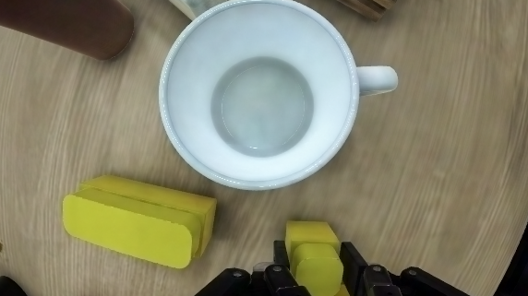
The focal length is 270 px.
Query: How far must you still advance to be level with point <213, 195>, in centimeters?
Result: 3.3 cm.
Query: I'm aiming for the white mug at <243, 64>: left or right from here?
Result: Left.
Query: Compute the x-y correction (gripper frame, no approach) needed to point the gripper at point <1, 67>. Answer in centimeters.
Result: 31.3 cm left, then 16.8 cm up.
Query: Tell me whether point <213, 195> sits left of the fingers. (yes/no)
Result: Yes.
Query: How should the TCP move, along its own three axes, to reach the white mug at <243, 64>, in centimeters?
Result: 4.5 cm left, then 12.4 cm up, then 2.4 cm forward.
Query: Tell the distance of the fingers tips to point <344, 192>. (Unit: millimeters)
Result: 55 mm.
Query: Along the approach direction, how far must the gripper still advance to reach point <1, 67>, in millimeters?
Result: 34 mm.
